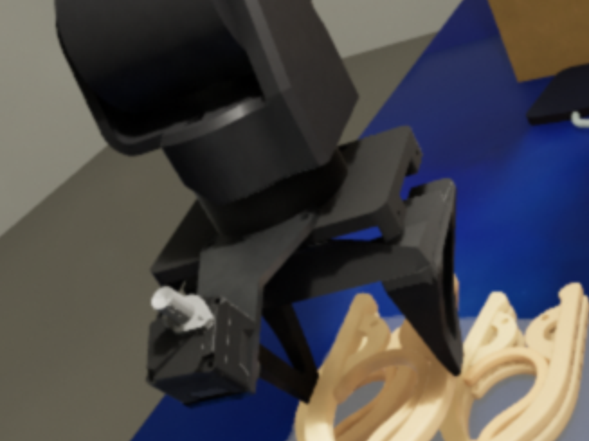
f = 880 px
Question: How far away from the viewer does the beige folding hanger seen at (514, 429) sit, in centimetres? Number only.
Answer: 40.5

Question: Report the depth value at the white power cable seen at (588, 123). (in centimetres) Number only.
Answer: 67.0

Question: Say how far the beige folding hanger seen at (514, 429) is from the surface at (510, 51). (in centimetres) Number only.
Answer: 48.5

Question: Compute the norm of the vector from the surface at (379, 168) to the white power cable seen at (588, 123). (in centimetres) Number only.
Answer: 39.8

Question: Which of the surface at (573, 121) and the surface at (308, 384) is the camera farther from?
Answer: surface at (573, 121)

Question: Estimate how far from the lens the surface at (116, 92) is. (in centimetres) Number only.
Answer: 31.0

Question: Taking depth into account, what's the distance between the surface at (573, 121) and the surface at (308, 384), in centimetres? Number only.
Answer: 39.0

